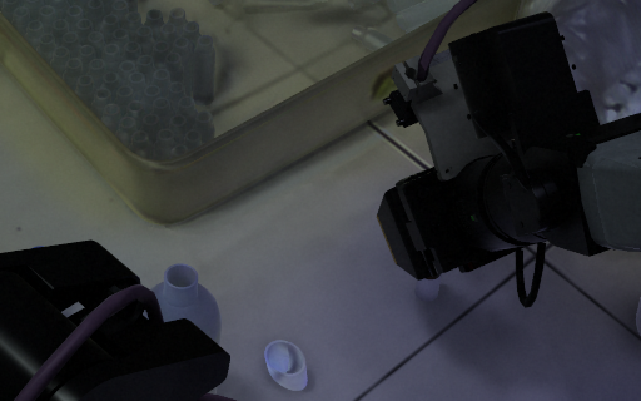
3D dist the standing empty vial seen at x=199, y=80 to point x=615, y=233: 0.48 metres
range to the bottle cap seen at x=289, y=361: 1.32 metres
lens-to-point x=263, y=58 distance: 1.50 metres
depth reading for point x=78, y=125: 1.39 metres
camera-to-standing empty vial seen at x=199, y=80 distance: 1.44 metres
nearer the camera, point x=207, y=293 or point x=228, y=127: Point x=207, y=293
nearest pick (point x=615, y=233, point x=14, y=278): Point x=14, y=278
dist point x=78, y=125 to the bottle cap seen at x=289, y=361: 0.23 metres
